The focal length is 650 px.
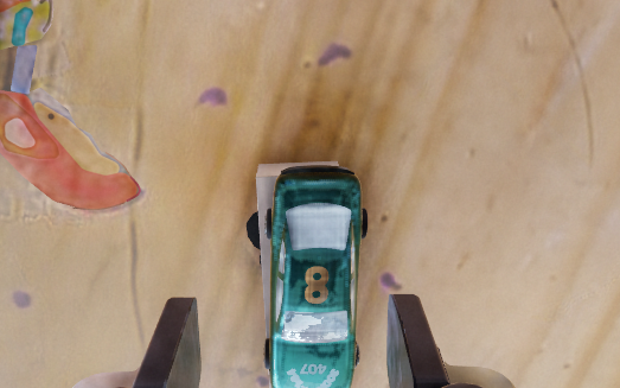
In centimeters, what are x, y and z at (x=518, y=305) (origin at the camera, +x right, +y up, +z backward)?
(7.0, -3.7, -21.8)

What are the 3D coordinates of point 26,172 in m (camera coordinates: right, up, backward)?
(-0.088, 0.007, -0.202)

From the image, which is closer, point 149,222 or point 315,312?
point 315,312

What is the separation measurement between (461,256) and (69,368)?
0.14m

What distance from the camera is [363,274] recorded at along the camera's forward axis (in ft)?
0.70

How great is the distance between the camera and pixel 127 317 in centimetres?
21.7

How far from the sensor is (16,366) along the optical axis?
22.2cm

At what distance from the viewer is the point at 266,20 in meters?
0.19

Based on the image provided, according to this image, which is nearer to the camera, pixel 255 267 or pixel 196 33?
pixel 196 33

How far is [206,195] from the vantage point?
0.20 metres

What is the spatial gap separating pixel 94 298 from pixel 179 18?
0.10 metres

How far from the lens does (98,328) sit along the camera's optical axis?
21.8cm

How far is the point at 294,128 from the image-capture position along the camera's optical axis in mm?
199

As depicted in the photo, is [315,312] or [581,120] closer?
[315,312]

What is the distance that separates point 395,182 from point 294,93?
0.138 feet

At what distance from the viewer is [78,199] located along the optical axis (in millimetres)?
205

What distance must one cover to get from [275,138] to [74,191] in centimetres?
6.6
